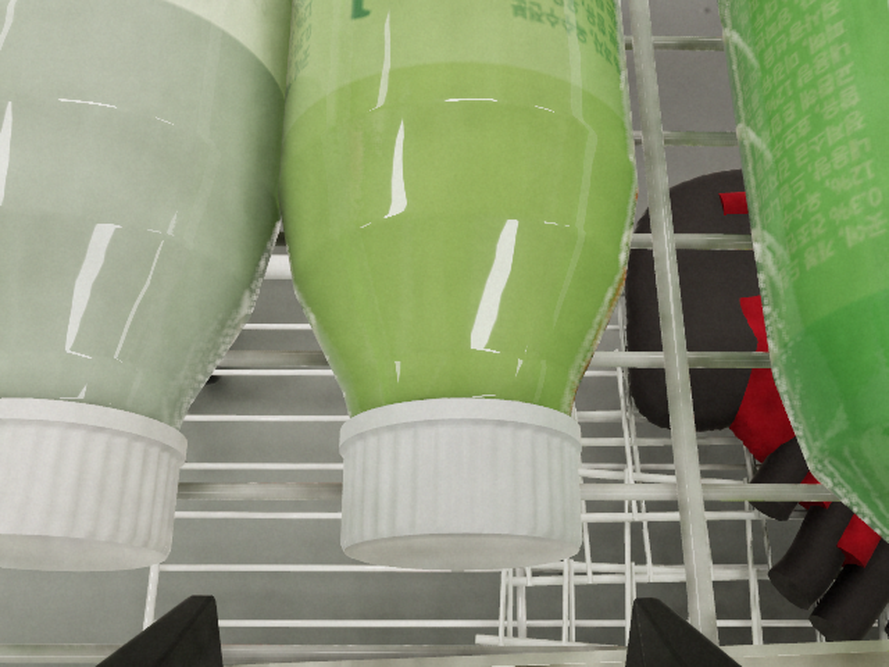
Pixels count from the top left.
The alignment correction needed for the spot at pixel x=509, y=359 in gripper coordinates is 10 mm right and 31 mm up.
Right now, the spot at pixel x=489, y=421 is 28 mm from the gripper tips.
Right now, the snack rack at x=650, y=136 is 105 mm from the gripper tips.
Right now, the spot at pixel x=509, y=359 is 36 mm from the gripper tips.
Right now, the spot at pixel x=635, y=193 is 66 mm from the gripper tips.
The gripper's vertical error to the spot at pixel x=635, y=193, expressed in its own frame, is 46 mm up.
